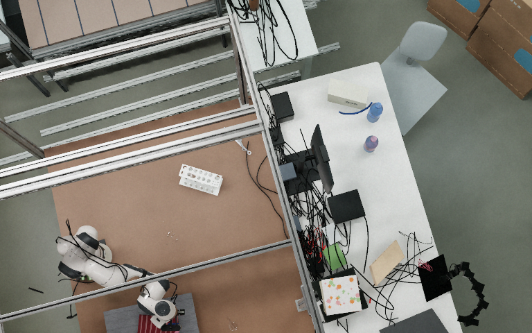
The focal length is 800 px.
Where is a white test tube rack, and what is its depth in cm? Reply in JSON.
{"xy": [208, 184], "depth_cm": 421.3}
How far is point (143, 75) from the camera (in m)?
5.18
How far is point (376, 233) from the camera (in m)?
4.25
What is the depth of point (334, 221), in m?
4.21
